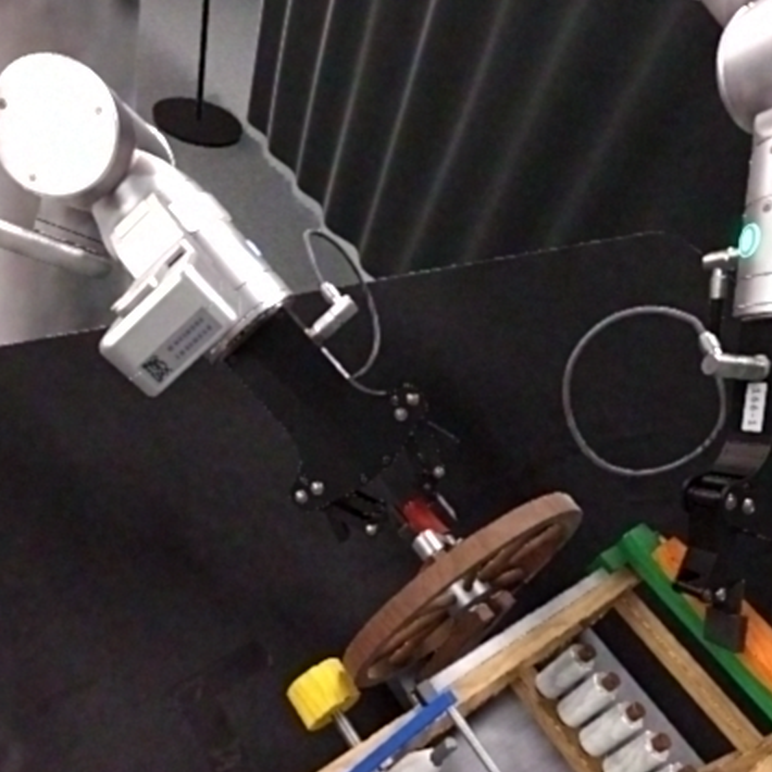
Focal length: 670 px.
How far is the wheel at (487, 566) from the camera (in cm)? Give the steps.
Actual size ≈ 12.5 cm
Edge pixels: (346, 674), (573, 502)
Apparent size = √((573 − 346)² + (674 − 502)²) = 285 px
Distance from the camera = focal length × actual size ÷ apparent size = 670 × 12.5 ÷ 285 = 29.4 cm
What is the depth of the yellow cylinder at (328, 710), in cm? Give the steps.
Actual size ≈ 2.8 cm
Edge pixels: (306, 725), (358, 691)
Apparent size = √((358 − 306)² + (725 − 691)²) = 62 px
Distance from the camera = focal length × actual size ÷ apparent size = 670 × 2.8 ÷ 62 = 30.3 cm
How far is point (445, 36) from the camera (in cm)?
141.2
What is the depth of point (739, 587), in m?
0.306
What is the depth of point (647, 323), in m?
0.724
